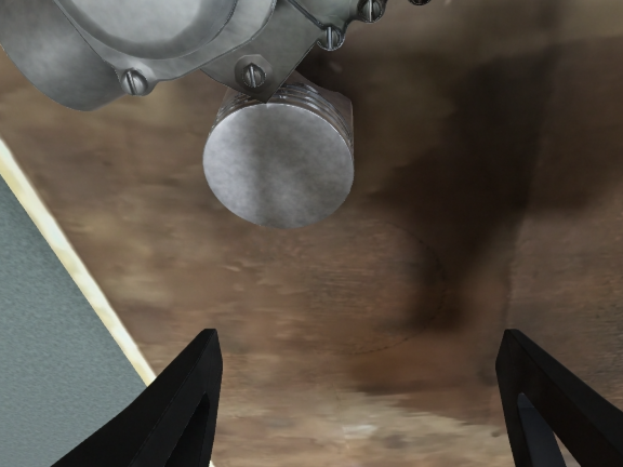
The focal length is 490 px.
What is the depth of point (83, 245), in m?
0.247
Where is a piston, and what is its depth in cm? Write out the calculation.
Location: (251, 159)
Opposite edges: (203, 149), (353, 149)
Size in the image = 353 - 203 = 150 px
Real size ≈ 4.9 cm
Depth = focal length * real size / size in the image = 490 * 4.9 / 150 = 16.0 cm
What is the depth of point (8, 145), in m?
0.208
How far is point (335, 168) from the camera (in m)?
0.164
